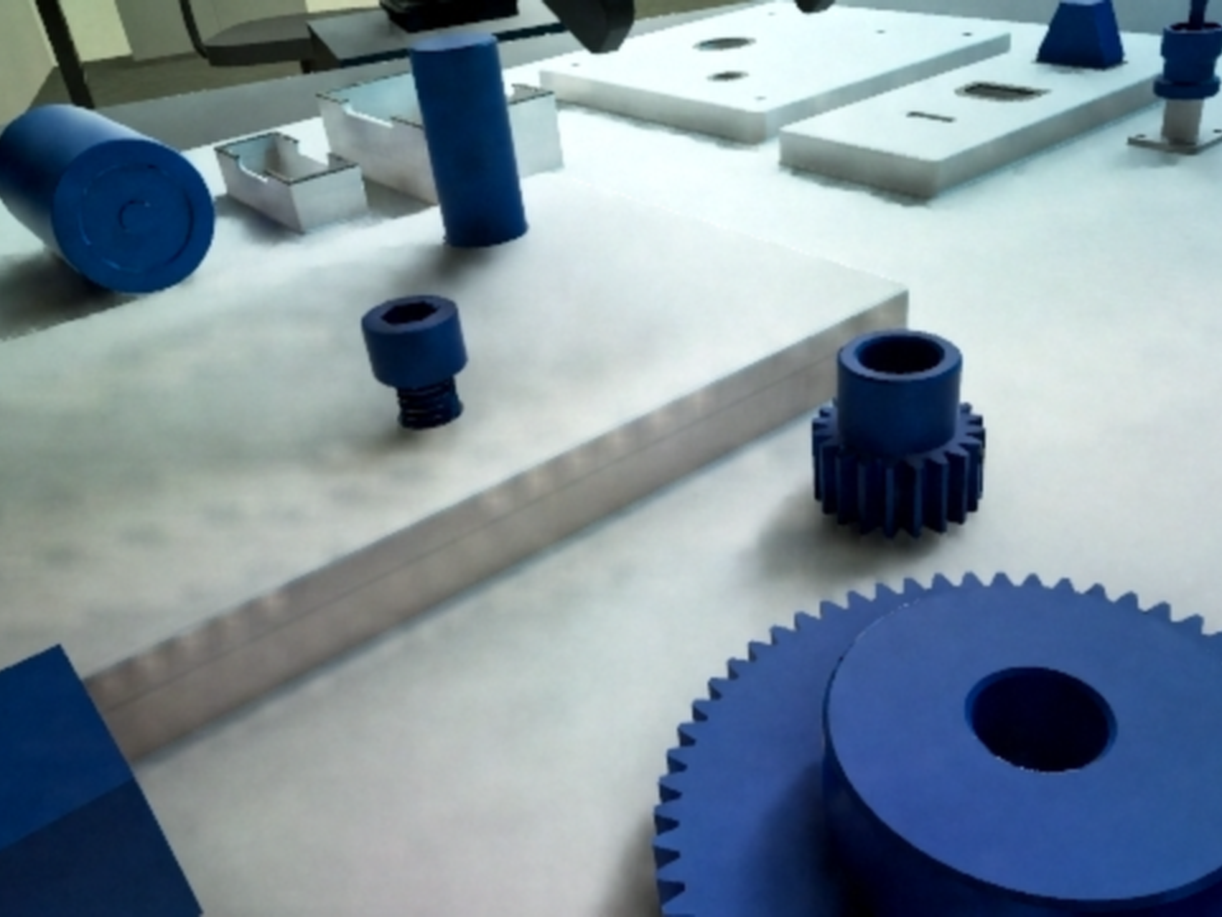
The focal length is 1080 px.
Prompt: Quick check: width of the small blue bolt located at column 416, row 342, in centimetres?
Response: 1.2

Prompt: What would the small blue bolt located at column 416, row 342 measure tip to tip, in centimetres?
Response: 1.8

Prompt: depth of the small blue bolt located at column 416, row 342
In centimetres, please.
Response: 13.8

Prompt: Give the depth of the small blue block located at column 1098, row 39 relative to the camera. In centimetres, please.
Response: 28.9

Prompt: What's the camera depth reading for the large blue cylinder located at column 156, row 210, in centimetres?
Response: 23.6

